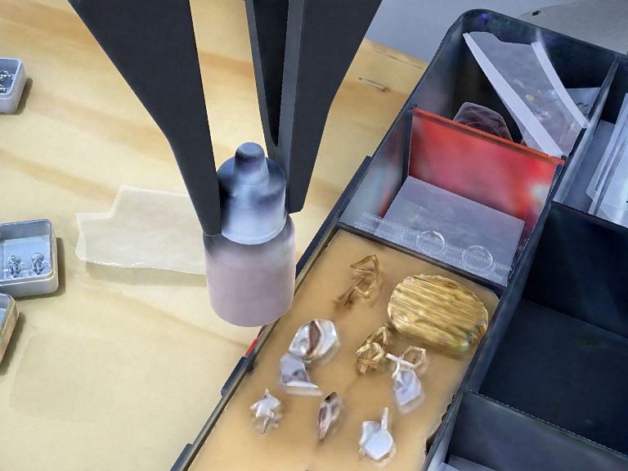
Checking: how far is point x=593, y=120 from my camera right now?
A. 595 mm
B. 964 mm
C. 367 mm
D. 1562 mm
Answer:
C. 367 mm
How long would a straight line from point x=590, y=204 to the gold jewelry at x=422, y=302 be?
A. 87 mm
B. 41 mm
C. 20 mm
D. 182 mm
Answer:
A. 87 mm
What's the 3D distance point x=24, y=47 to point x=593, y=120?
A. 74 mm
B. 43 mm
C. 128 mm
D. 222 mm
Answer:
D. 222 mm
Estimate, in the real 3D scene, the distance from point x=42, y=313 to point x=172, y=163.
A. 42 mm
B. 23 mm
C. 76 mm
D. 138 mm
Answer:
C. 76 mm
